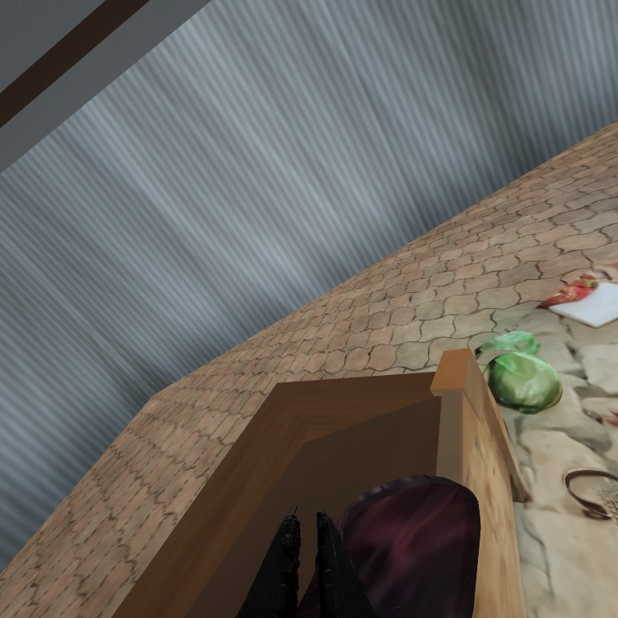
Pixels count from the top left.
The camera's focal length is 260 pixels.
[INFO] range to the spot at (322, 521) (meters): 0.075
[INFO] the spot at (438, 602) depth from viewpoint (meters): 0.146
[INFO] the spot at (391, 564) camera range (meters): 0.139
